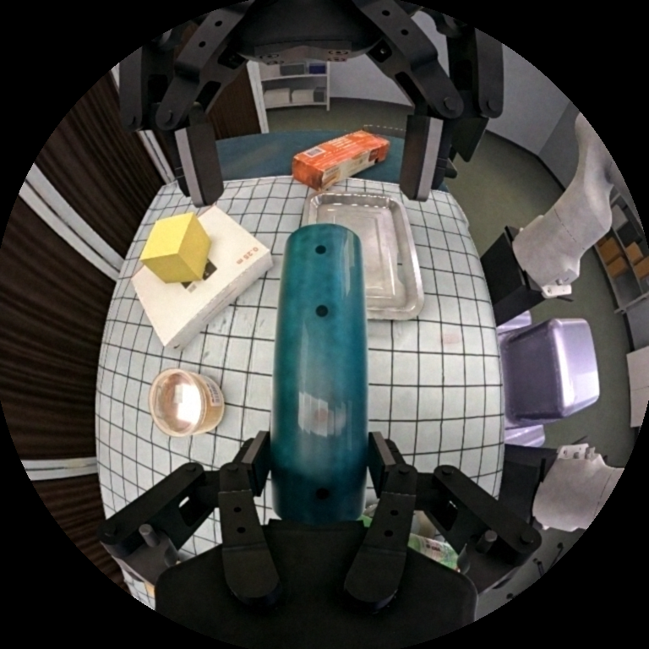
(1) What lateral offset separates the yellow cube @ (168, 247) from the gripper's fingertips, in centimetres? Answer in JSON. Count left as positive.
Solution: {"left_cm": 18.9}
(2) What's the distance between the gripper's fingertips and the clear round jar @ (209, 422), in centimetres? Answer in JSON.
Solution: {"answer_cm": 18.1}
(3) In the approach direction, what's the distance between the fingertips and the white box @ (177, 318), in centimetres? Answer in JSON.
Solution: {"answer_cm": 15.3}
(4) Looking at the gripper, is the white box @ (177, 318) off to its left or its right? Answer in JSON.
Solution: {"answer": "left"}
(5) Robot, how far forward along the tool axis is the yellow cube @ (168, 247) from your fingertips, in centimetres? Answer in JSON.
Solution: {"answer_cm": 11.0}
